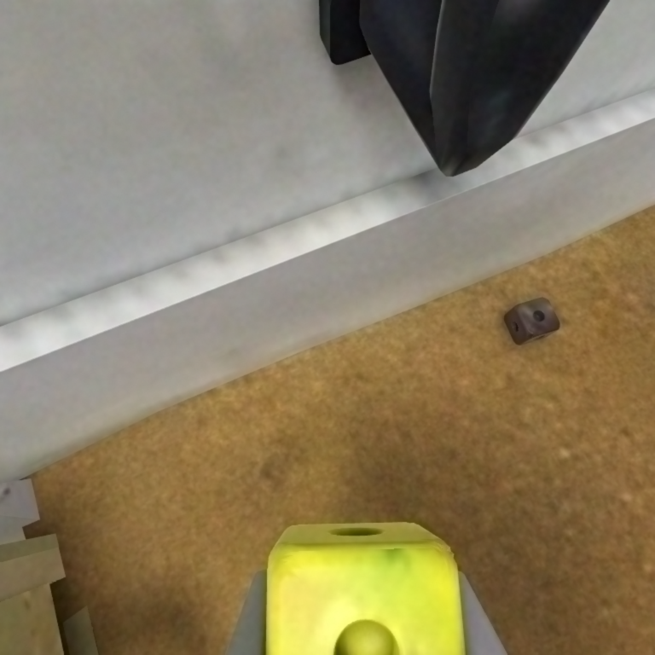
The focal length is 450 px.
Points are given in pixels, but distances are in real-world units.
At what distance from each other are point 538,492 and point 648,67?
34.6 cm

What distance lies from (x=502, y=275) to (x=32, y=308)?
1.417 feet

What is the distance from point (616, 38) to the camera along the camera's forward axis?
197mm

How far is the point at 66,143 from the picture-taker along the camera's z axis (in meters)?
0.132

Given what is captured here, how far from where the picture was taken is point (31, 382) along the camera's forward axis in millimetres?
221

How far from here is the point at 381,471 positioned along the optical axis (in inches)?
16.68

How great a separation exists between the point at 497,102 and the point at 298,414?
14.77 inches

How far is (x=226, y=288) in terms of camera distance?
0.706 ft

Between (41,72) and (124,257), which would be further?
(124,257)

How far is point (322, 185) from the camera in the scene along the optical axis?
205 millimetres

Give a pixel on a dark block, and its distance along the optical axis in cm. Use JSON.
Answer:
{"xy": [533, 321], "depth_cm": 43.1}

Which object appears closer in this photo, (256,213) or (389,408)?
(256,213)

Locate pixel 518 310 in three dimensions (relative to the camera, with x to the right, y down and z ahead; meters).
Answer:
(0.185, -0.017, 0.435)

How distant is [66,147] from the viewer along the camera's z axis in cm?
13.3

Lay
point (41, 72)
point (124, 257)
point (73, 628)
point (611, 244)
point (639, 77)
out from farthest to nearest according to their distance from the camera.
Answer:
1. point (611, 244)
2. point (73, 628)
3. point (639, 77)
4. point (124, 257)
5. point (41, 72)

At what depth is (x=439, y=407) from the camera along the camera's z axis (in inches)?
17.40

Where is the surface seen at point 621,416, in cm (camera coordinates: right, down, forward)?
(28.9, 8.8, 44.1)

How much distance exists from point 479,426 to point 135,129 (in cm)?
39.6
